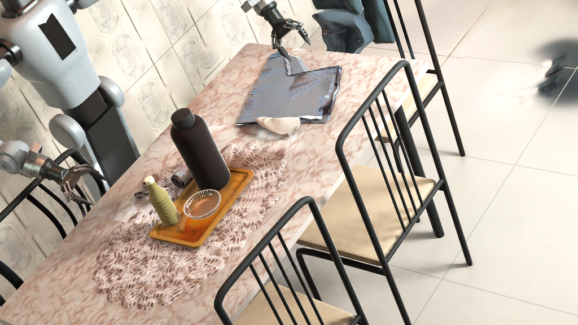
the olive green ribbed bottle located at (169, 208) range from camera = 2.93 m
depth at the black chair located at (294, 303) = 3.03 m
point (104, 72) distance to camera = 4.01 m
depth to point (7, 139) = 3.69 m
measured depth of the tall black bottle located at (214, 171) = 2.98 m
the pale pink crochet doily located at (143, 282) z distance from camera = 2.83 m
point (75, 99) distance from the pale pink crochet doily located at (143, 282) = 0.79 m
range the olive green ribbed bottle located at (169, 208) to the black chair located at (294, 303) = 0.50 m
